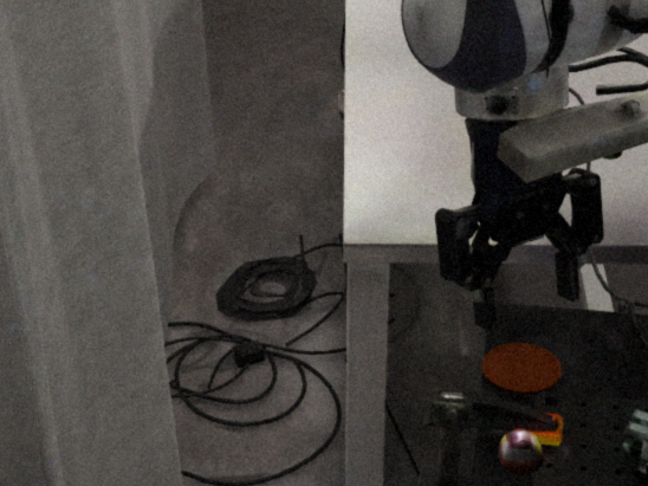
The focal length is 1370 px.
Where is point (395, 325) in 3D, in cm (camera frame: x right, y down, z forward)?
(13.7, 15.9, 261.4)

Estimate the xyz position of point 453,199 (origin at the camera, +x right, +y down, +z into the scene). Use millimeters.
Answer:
(149, -50, 1571)

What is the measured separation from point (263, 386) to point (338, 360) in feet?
0.514

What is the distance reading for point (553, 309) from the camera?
1.210 m

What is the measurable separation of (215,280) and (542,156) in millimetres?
1843

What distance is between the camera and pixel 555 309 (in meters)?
1.210

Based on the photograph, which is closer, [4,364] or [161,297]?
[4,364]

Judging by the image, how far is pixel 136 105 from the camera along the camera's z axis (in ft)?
7.230

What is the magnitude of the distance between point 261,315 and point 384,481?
1.717 feet

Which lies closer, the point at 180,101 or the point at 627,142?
the point at 627,142

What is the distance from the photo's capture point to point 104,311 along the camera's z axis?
4.184 feet

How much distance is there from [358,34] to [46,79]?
0.885 m

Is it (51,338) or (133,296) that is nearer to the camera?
(51,338)

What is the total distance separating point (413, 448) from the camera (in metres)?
2.315

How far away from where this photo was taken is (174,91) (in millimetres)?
2774

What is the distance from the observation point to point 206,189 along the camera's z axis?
3.050 m

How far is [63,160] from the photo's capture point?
1173 mm
